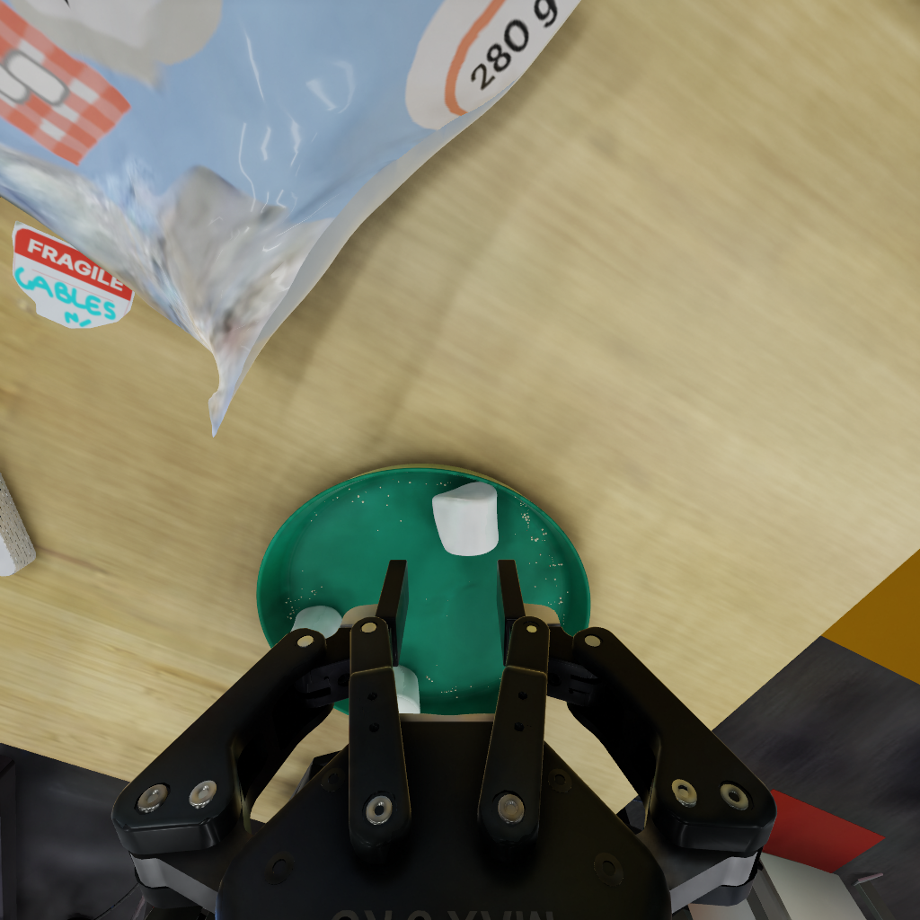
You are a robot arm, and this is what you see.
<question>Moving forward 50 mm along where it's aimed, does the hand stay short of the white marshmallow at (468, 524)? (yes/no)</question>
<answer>no</answer>
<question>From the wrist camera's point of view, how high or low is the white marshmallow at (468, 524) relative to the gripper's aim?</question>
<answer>up: 14 mm</answer>
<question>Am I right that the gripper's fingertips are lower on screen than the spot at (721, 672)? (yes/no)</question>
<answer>no</answer>
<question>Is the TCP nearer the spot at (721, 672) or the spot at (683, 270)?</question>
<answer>the spot at (683, 270)</answer>
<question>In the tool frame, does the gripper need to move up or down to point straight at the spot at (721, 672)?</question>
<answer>down</answer>
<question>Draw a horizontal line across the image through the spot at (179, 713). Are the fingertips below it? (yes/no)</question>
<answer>no</answer>
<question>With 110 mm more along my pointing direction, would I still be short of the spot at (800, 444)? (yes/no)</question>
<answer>no</answer>
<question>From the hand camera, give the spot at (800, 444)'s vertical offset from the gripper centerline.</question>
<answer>up: 44 mm</answer>
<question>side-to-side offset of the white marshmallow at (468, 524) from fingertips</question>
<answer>right: 7 mm</answer>
